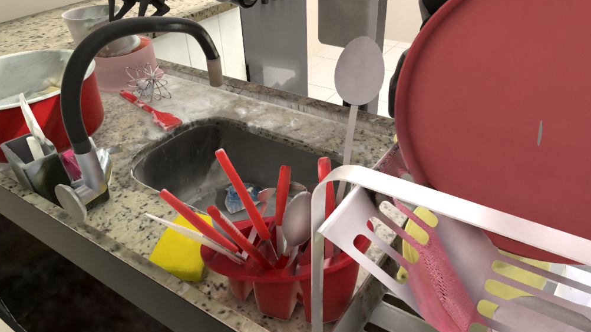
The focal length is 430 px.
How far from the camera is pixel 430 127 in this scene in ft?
1.295

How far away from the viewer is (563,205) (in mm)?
351

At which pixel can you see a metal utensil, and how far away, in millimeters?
(357, 76), 440 millimeters

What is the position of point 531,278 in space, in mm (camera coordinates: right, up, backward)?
(259, -123, -467)

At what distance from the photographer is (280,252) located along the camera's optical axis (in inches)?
21.78

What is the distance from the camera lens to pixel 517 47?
325 millimetres

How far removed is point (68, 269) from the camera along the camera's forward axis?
1.500 metres

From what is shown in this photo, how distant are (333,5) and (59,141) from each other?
2.698 feet

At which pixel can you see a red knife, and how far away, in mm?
[258,221], 518 mm

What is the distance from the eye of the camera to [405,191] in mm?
279

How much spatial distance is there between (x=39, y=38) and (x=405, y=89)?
1499 mm

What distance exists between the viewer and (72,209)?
1.746ft

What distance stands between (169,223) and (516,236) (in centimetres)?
35.0

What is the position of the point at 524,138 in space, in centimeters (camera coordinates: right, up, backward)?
(18.7, 2.2, -34.8)

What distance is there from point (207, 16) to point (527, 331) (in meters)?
1.644

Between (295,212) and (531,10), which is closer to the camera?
(531,10)

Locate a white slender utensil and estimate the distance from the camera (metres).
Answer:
[207,240], 0.454 metres

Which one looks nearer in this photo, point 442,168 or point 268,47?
point 442,168

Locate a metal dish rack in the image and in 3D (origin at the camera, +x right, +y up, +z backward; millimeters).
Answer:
[448, 265], at (130, -84, -362)

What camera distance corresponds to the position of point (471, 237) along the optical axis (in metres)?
0.393

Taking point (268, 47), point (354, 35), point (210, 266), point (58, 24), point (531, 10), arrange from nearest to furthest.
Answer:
point (531, 10), point (210, 266), point (354, 35), point (58, 24), point (268, 47)
